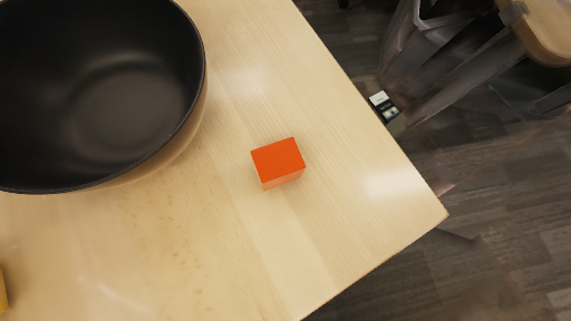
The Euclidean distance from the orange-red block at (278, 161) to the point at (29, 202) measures 209 mm.
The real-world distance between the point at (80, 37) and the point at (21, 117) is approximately 83 mm.
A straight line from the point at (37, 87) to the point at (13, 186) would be 111 mm long.
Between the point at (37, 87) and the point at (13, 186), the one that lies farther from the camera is the point at (37, 87).
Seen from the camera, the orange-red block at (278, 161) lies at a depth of 172 mm.
